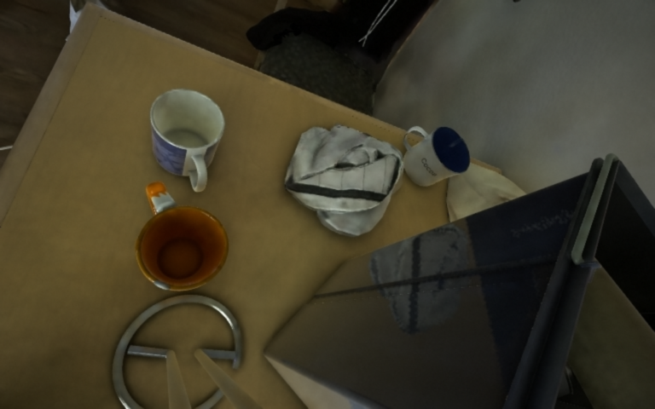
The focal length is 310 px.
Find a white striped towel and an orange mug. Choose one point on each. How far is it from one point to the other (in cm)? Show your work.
White striped towel: at (345, 172), depth ≈ 47.7 cm
Orange mug: at (162, 248), depth ≈ 37.6 cm
Difference across the image ≈ 25.3 cm
Depth difference = 47.7 − 37.6 = 10.1 cm
Total distance = √(difference across the image² + depth difference²) = √(25.3² + 10.1²) = 27.2 cm
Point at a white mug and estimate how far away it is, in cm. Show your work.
Position in the image: (431, 153)
Edge pixels: (404, 155), (469, 155)
Size in pixels = 469 − 404 = 65 px
Physical size ≈ 12.3 cm
Depth = focal length × physical size / size in pixels = 310 × 12.3 / 65 = 58.7 cm
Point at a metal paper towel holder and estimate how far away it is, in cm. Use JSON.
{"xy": [223, 379], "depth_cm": 20.1}
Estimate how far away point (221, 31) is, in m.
1.443
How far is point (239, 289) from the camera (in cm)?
41.0
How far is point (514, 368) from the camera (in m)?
0.129
